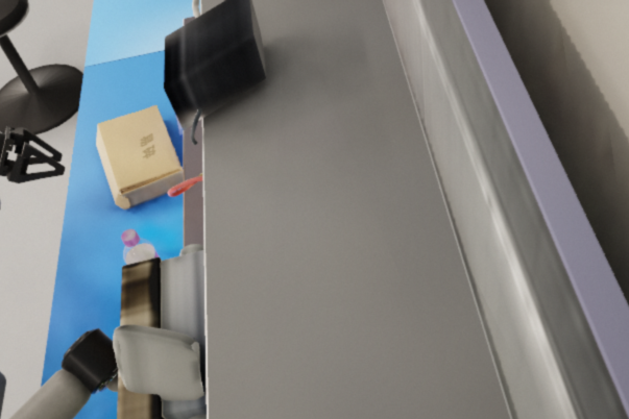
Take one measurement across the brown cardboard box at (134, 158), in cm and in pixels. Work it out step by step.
True size: about 18.2 cm
Edges: (104, 169), (174, 145)
Size in the image = sqrt((174 - 104)^2 + (169 - 145)^2) = 74 px
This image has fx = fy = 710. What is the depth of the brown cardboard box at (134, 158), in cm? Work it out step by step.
Distance = focal length * true size / size in the image = 710 * 18.2 / 74 = 174.6 cm
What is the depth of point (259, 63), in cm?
78.3
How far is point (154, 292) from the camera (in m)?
0.812
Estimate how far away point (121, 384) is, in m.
0.747
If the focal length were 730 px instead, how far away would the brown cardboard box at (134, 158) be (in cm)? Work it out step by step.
Distance = focal length * true size / size in the image = 730 * 18.2 / 74 = 179.5 cm
